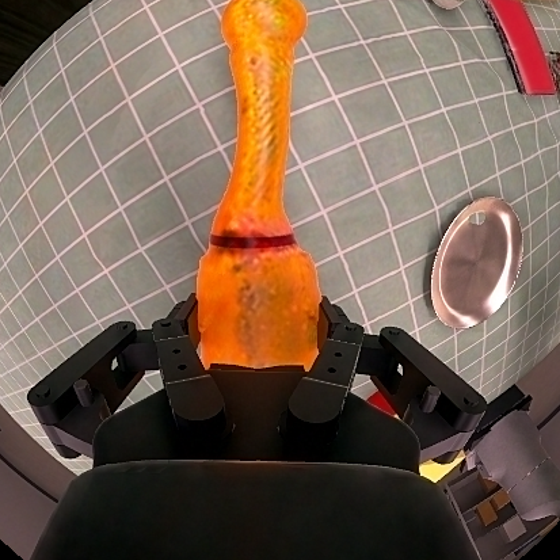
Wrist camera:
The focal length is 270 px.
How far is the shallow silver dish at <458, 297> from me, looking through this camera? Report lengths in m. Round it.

0.24 meters

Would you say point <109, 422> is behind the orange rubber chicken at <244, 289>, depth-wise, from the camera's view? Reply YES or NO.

NO

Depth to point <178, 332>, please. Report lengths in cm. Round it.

10 centimeters

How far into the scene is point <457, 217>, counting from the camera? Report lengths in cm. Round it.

19 centimeters

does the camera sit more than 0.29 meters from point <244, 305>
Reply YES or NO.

NO

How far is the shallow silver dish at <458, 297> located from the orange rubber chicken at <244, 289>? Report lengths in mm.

238 millimeters

